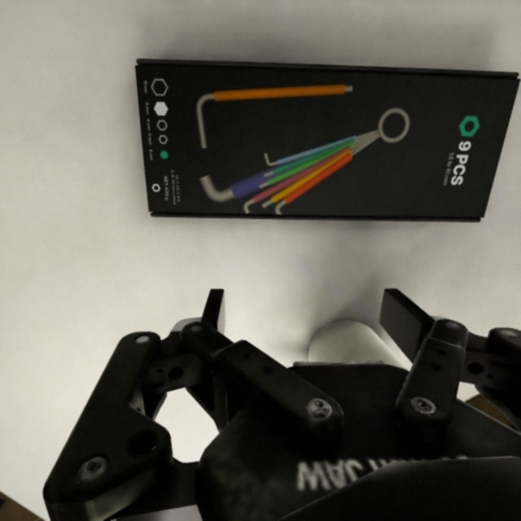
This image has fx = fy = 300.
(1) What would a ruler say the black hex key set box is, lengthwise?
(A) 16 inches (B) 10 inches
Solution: B
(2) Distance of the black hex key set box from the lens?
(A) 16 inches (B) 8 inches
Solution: B
